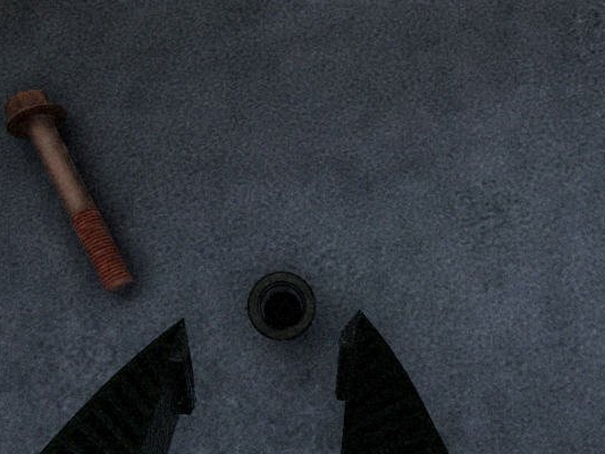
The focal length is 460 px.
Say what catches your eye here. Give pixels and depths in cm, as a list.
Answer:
- copper bolt [58, 164]: 15.1 cm
- black sleeve [258, 314]: 11.9 cm

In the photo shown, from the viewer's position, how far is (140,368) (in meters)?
0.09

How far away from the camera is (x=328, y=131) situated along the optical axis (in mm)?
172

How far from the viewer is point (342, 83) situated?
17.6 centimetres

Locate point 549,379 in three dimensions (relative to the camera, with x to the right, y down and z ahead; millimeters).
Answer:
(80, 50, 153)

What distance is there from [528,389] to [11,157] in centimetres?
19.6

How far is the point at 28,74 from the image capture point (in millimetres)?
173

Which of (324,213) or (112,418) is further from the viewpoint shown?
(324,213)

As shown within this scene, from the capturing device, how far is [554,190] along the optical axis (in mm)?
169

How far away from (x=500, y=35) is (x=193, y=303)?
0.15 meters

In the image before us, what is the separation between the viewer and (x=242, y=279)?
158 millimetres

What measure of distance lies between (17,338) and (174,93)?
0.10m

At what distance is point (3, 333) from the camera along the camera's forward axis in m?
0.15

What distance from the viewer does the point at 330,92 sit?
0.575 ft

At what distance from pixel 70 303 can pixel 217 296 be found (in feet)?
0.16

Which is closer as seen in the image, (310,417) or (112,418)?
(112,418)

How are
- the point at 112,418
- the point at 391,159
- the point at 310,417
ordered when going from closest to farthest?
the point at 112,418, the point at 310,417, the point at 391,159

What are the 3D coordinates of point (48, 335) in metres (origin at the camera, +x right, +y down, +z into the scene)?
(-0.085, 0.036, 0.151)
